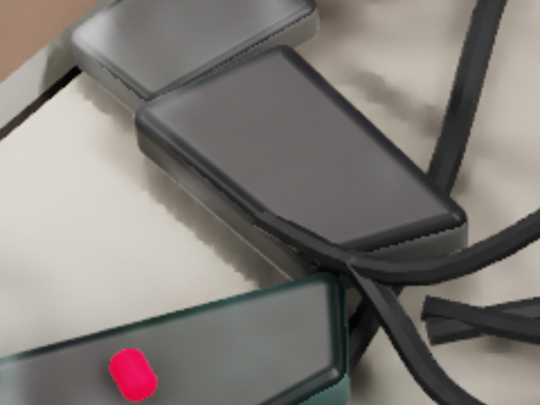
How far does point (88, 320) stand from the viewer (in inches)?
18.58

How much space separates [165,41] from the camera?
49.5 cm

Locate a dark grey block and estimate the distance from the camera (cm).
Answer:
(354, 192), 46.8 cm

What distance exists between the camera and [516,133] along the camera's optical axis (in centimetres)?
49.2

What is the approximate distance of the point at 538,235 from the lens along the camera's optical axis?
0.443m

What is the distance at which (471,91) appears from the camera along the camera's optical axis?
1.607 feet

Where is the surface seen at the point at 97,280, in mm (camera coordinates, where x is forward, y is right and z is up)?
(477, -33, -15)

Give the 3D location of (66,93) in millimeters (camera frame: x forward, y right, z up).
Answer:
(502, -41, 22)

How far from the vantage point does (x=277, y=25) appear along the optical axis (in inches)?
19.54

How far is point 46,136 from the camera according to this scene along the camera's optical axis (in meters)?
0.497

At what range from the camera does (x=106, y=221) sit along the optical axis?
48.4cm
